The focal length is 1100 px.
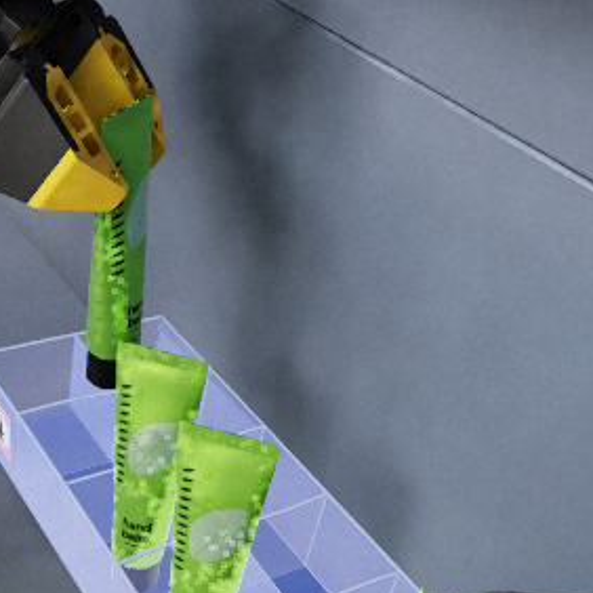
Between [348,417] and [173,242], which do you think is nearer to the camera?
[348,417]

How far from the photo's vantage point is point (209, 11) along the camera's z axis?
618mm

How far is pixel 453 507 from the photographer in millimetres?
522

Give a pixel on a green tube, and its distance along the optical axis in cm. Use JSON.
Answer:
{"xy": [211, 497], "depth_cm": 48.7}

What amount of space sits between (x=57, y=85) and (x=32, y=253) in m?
0.436

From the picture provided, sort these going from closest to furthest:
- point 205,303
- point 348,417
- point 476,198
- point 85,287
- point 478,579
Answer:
point 476,198 → point 478,579 → point 348,417 → point 205,303 → point 85,287

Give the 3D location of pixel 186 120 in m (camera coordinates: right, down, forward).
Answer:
(-0.066, -0.105, 0.660)

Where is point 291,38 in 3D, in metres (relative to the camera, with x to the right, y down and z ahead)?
(-0.003, -0.131, 0.560)

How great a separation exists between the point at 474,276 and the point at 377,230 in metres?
0.066

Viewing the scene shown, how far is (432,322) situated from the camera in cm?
51.1

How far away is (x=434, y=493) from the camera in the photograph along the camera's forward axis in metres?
0.531

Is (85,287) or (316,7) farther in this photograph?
(85,287)

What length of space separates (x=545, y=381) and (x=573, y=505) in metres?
0.052

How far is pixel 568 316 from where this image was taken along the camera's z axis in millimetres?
443

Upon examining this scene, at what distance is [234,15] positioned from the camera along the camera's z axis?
0.598 metres

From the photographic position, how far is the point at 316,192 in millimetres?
566

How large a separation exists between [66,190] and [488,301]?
0.188 meters

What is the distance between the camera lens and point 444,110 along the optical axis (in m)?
0.480
